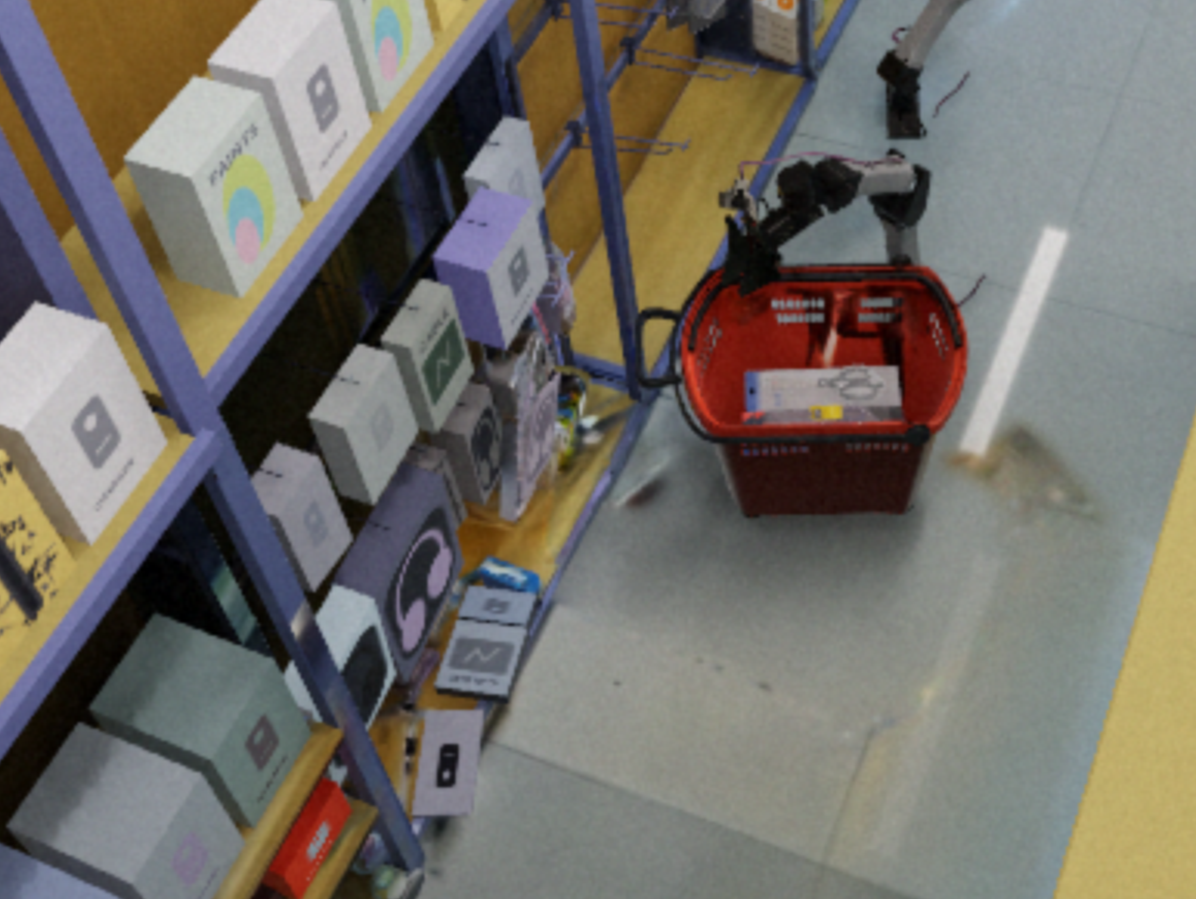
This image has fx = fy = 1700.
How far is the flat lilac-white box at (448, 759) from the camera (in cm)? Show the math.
Real size ≈ 18.2 cm
Edge pixels: (442, 814), (454, 710)
Size in pixels = sqrt((454 - 442)^2 + (814 - 710)^2) = 105 px
Distance = focal length * real size / size in pixels = 1700 * 18.2 / 105 = 294.7 cm
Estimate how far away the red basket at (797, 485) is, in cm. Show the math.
Real size ≈ 46.1 cm
Edge pixels: (800, 264), (805, 514)
Size in pixels = sqrt((805 - 800)^2 + (514 - 264)^2) = 250 px
Distance = focal length * real size / size in pixels = 1700 * 46.1 / 250 = 313.5 cm
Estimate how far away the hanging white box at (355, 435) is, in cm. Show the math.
Real size ≈ 18.7 cm
Edge pixels: (331, 476), (396, 368)
Size in pixels = sqrt((396 - 331)^2 + (476 - 368)^2) = 126 px
Distance = focal length * real size / size in pixels = 1700 * 18.7 / 126 = 252.3 cm
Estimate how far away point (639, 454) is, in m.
3.32
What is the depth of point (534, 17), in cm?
306.2
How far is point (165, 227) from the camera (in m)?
1.92
